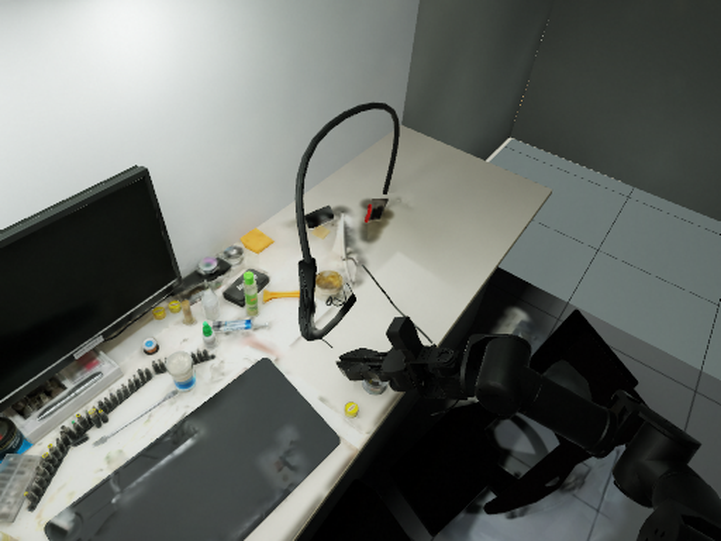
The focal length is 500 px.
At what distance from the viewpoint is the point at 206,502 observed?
2.928ft

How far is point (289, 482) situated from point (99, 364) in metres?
0.472

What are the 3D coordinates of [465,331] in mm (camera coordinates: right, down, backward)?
(453, 265, -2145)

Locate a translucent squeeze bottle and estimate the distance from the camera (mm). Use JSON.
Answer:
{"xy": [210, 310], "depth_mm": 1146}

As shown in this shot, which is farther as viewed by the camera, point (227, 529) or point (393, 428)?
point (393, 428)

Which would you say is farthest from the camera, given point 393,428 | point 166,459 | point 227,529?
point 393,428

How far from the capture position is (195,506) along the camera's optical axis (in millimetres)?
886

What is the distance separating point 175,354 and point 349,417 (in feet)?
1.249

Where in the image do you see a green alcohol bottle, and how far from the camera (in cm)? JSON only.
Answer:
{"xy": [252, 295], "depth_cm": 114.2}

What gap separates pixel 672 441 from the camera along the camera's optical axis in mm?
739

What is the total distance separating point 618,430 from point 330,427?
1.719 ft

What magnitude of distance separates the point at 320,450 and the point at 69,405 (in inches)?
19.77

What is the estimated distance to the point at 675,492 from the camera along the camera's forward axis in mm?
654

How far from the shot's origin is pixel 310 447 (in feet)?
3.202

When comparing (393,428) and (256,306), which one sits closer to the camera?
(256,306)

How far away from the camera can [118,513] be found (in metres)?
0.870

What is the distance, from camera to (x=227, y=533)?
86.0 cm

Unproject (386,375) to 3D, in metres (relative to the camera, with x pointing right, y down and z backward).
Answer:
(0.049, 0.197, -0.931)

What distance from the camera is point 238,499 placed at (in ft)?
2.952

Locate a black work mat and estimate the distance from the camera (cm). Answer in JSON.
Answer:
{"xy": [227, 472], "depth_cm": 93.1}
